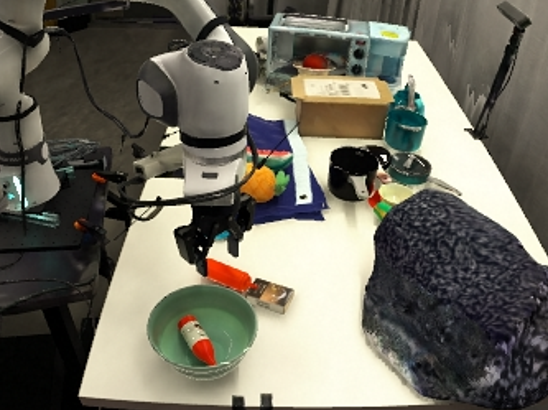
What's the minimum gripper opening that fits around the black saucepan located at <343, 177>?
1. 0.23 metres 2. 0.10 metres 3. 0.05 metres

2

